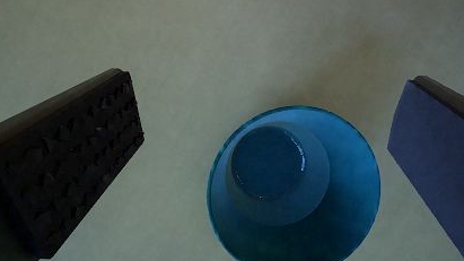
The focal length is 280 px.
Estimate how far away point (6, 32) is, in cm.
16.7
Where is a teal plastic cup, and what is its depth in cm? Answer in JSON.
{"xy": [315, 163], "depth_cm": 15.9}
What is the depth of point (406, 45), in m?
0.198
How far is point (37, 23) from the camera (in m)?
0.168
